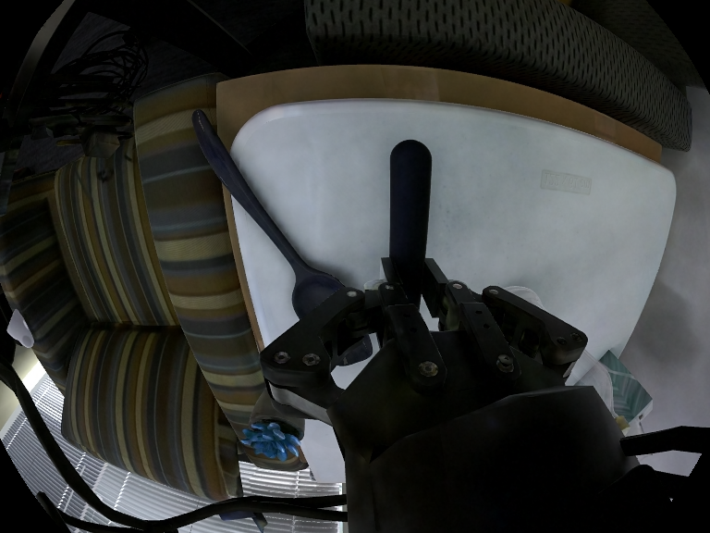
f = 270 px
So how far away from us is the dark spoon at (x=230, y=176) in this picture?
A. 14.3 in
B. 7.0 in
B.
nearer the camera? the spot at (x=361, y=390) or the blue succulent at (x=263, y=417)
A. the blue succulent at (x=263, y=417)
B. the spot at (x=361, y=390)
B.
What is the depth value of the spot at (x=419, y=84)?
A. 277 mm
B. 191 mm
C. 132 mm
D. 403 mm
B.
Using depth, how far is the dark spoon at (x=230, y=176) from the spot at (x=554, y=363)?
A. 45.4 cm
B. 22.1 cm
B.
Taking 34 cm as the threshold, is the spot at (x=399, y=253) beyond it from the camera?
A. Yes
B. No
B.
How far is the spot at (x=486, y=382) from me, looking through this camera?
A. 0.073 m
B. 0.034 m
A.
